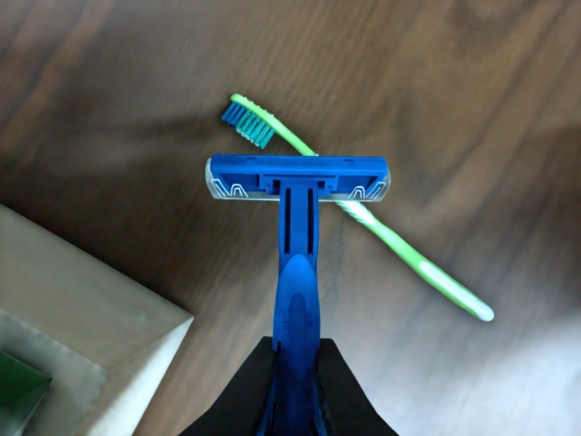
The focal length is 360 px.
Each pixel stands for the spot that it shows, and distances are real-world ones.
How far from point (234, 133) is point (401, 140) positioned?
0.097 m

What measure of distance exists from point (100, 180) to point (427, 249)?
194 millimetres

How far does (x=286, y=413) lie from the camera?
0.082 metres

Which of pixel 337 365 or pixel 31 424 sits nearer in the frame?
pixel 337 365

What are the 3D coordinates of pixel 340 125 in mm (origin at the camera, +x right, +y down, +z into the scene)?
(29, -54, 212)

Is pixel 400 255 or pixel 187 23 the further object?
pixel 187 23

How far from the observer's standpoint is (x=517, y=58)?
0.694 ft

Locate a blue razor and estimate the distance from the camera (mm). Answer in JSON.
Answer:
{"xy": [268, 175], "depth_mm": 86}

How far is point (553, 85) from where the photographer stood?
0.688 ft

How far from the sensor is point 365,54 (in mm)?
214

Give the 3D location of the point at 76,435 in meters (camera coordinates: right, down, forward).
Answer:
(-0.068, 0.069, 0.116)

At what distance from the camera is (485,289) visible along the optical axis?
0.203 m

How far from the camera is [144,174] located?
213 millimetres

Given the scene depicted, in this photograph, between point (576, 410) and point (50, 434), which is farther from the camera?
point (576, 410)

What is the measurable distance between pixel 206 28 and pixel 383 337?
208mm

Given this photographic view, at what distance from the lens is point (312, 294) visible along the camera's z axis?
0.261 feet

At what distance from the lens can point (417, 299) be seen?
20.4 cm

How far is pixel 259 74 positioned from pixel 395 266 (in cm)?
13.7
